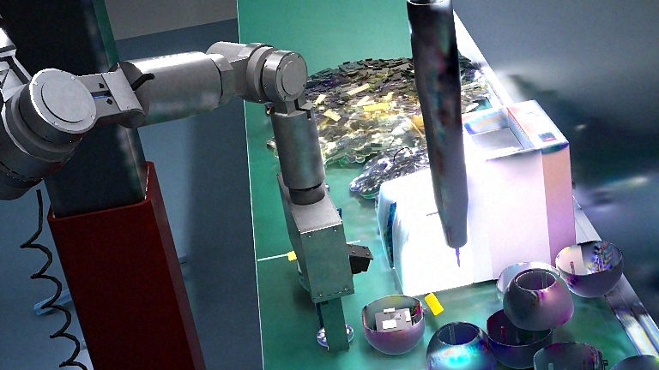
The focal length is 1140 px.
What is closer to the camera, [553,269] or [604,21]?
[553,269]

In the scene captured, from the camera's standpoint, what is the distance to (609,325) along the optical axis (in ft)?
3.937

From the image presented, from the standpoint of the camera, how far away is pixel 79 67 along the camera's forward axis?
1.405m

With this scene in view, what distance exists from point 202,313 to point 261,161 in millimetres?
1219

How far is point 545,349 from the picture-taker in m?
1.119

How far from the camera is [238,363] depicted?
2629 millimetres

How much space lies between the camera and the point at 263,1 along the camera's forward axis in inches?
95.29

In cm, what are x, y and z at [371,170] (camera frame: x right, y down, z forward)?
(5.7, -1.9, 156.1)

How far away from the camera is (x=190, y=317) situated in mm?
1685

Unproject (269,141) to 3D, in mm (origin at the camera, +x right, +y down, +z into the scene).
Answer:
(-93, -66, 1748)

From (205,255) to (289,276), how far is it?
1743 millimetres

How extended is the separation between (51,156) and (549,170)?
56.1 centimetres

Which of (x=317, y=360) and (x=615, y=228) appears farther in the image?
(x=615, y=228)

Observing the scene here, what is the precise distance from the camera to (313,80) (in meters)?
1.907

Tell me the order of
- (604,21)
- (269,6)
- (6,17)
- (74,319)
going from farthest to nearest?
1. (74,319)
2. (269,6)
3. (604,21)
4. (6,17)

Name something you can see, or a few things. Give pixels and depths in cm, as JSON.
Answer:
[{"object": "dark grey tapered cylinder", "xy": [430, 56], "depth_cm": 113.5}, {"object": "purple housing", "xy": [401, 346], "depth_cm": 119.5}]

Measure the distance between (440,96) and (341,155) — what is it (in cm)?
48.6

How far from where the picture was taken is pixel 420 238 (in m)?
1.265
